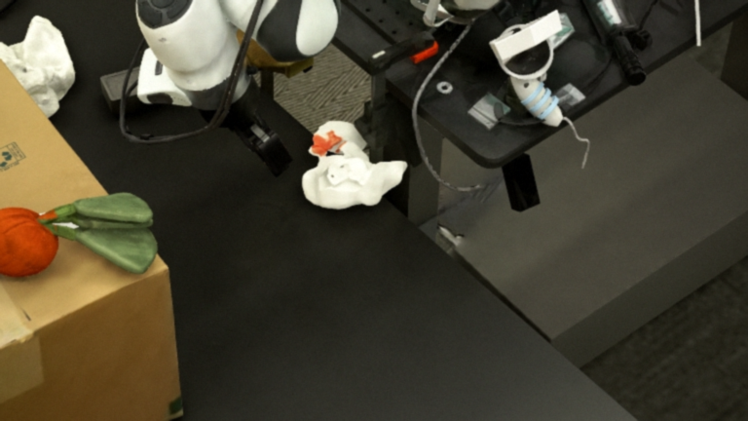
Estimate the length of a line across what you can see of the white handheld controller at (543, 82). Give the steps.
Physical size ≈ 12.7 cm
Edges: (522, 24), (559, 123)
Apparent size = √((559 − 522)² + (123 − 24)²) = 106 px
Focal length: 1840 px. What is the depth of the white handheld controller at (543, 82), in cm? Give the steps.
Depth = focal length × physical size ÷ apparent size = 1840 × 12.7 ÷ 106 = 220.5 cm
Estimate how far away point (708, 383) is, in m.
3.034
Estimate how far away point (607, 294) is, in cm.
283.6
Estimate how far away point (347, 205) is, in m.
2.281
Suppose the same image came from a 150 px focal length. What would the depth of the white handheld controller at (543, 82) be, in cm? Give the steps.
Depth = focal length × physical size ÷ apparent size = 150 × 12.7 ÷ 106 = 18.0 cm
